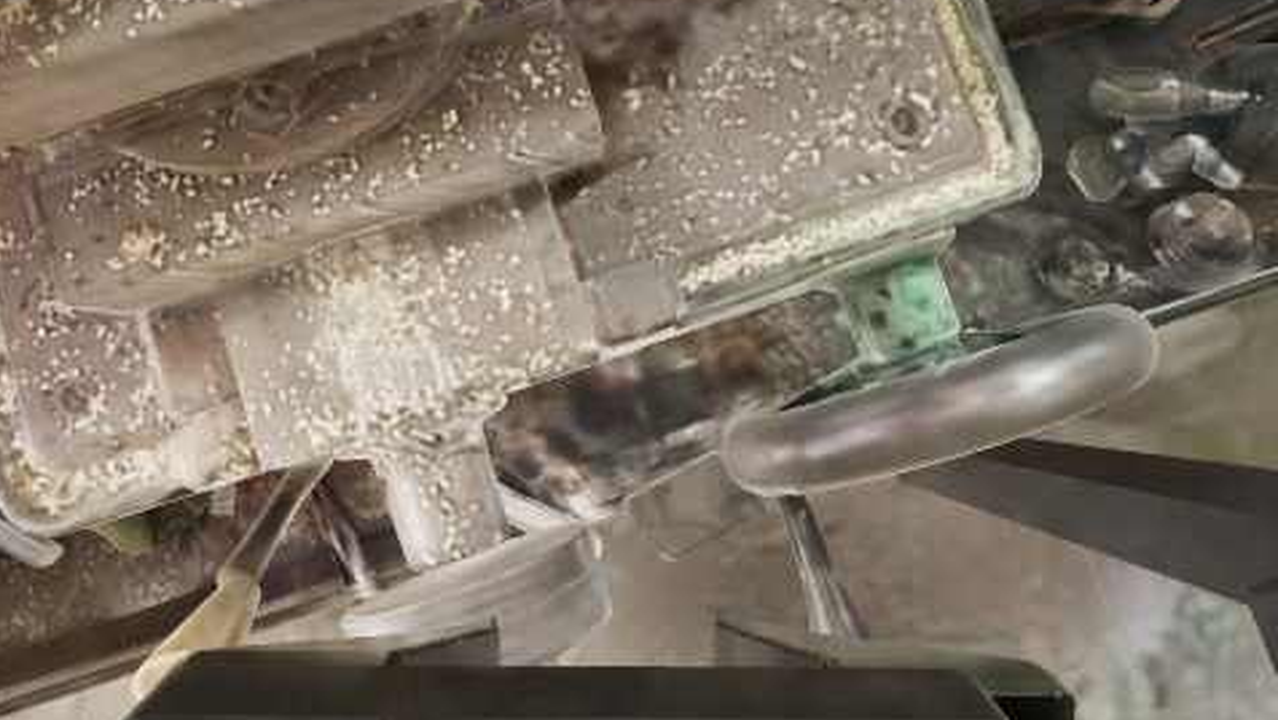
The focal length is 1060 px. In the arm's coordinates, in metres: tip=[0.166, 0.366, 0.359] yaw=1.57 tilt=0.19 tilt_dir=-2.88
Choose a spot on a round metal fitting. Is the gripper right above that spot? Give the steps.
Round metal fitting: at (1064, 275)
Where the gripper would land: (630, 482)
Gap right in the picture ≈ 0.195 m
Gap up in the picture ≈ 0.092 m
Picture right, in the arm's axes = (cos(yaw), sin(yaw)) = (cos(1.57), sin(1.57)) = (0.001, 1.000)
Picture up, in the arm's axes = (-sin(yaw), cos(yaw)) = (-1.000, 0.001)
Move = gap right × picture right + gap up × picture up = 0.195 × (0.001, 1.000) + 0.092 × (-1.000, 0.001) = (-0.092, 0.195) m
Goal = tip + move = (0.166, 0.366) + (-0.092, 0.195) = (0.074, 0.561) m
Length of the move = √((-0.092)² + 0.195²) = 0.216 m
Lined up (within 0.02 m)? 0.216 ≥ 0.02, so no
